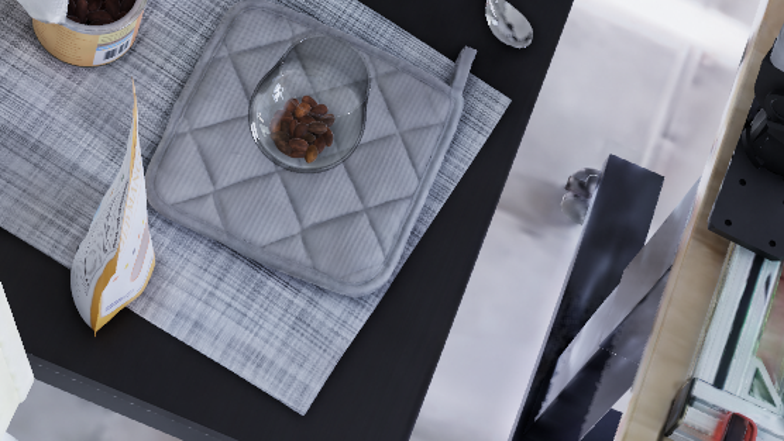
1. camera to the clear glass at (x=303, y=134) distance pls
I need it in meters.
1.76
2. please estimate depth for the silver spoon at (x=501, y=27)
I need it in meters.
1.95
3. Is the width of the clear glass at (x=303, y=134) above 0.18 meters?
No.
